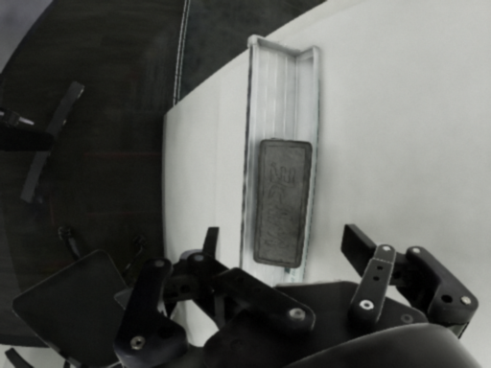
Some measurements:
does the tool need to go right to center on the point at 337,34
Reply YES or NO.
YES
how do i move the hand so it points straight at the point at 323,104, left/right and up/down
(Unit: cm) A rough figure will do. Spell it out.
six centimetres right and ten centimetres up
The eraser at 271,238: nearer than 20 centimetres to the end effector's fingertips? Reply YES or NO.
YES
